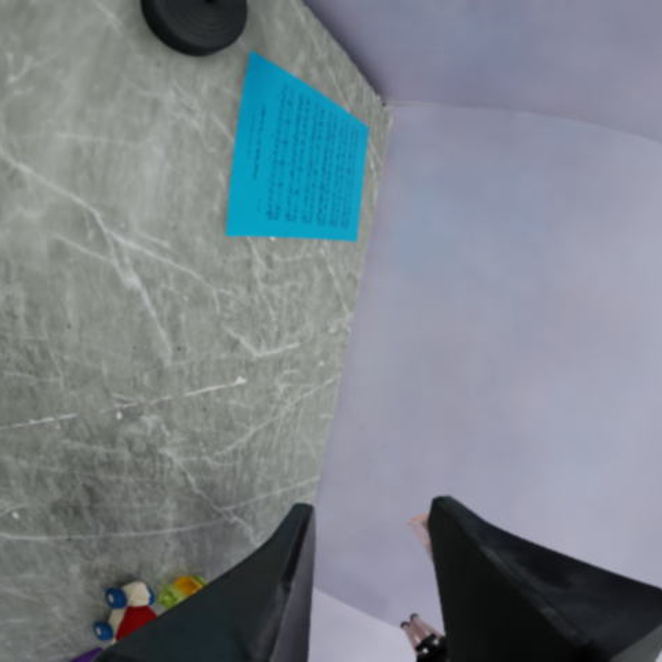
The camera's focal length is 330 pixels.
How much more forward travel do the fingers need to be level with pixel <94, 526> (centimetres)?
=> 14.9 centimetres.
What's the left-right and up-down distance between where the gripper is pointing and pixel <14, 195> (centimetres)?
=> 22.4 centimetres left, 15.9 centimetres up.
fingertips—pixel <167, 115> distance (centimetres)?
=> 31.9 centimetres.
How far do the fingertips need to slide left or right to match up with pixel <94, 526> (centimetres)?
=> 24.9 centimetres left.
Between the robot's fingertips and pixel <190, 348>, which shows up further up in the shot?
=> Pixel <190, 348>.
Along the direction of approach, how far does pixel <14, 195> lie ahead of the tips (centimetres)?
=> 2.5 centimetres.
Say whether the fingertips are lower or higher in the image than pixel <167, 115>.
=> Lower.
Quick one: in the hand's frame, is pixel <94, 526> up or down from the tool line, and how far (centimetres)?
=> 11.2 centimetres down.
